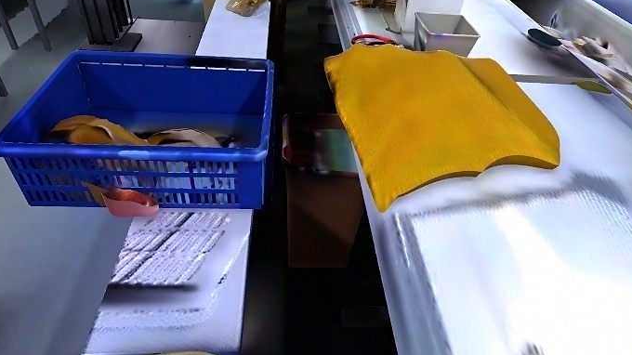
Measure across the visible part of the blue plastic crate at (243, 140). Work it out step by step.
True span ≈ 54.5 cm
Opposite edges: (3, 127), (275, 131)
Span in the image = sqrt((275 - 3)^2 + (131 - 127)^2) = 272 px
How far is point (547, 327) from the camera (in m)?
0.442
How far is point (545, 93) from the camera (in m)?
0.853
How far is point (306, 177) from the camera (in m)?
1.076
